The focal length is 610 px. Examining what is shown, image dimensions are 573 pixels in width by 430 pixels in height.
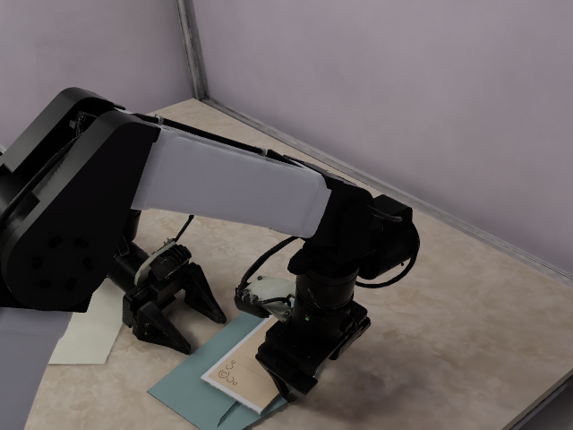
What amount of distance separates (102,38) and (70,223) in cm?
115.5

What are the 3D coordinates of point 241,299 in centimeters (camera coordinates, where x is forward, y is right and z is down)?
(68.5, -5.1, 9.5)

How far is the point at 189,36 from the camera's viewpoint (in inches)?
58.39

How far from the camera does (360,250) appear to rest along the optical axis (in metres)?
0.539

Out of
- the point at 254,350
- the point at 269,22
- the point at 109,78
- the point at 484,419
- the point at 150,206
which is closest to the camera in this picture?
the point at 150,206

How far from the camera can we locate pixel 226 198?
0.440 meters

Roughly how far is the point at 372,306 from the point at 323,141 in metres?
0.503

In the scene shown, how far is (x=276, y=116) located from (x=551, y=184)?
67.0cm

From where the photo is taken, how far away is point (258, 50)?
50.99 inches

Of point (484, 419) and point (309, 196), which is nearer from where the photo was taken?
point (309, 196)

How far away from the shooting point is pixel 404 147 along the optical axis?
3.380ft

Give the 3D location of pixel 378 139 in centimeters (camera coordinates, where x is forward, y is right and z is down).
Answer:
(107.9, 16.3, -13.4)

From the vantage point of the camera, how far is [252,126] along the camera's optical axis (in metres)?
1.382

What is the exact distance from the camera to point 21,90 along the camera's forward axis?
4.362 ft

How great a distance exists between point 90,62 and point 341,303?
1048 millimetres

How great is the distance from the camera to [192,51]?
4.966ft

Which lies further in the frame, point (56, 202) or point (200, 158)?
point (200, 158)
